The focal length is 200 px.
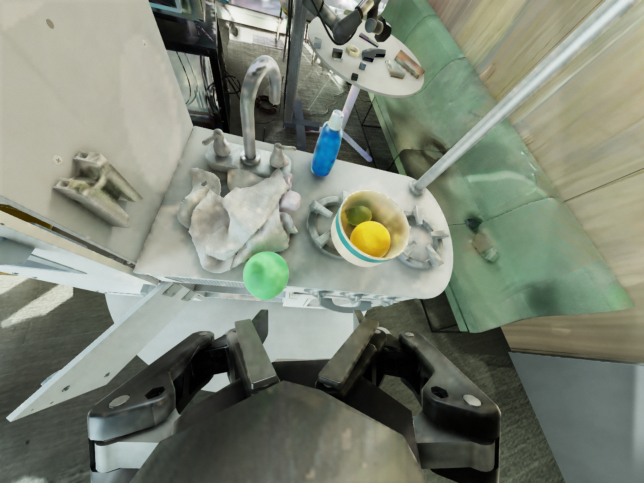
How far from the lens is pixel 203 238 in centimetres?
31.5

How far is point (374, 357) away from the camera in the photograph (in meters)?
0.102

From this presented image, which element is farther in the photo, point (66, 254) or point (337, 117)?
point (337, 117)

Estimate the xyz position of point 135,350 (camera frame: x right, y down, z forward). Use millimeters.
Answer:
(-408, 238, 445)

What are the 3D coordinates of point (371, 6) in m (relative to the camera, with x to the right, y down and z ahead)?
(0.259, -1.242, 1.072)

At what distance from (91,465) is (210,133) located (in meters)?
0.474

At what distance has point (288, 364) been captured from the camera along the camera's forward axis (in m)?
0.098

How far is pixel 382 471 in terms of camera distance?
38 mm

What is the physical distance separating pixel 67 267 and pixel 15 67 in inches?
9.21

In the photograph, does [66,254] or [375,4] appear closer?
[66,254]

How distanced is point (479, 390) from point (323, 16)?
1.656 metres

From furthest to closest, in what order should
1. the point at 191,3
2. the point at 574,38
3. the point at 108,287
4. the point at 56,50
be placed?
the point at 191,3 > the point at 108,287 > the point at 574,38 > the point at 56,50

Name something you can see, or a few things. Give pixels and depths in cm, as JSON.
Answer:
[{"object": "grey cloth towel", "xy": [260, 204], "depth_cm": 32.5}, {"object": "blue bottle", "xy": [328, 150], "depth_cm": 37.5}, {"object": "green vegetable", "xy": [364, 213], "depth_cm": 34.6}, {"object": "green ball", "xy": [263, 279], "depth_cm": 27.0}]

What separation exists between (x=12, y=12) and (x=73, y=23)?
4.8 cm

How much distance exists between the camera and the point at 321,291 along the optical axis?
38.0 centimetres

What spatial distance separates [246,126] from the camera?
319 mm

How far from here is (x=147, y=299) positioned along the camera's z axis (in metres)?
0.357

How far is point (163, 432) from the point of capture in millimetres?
70
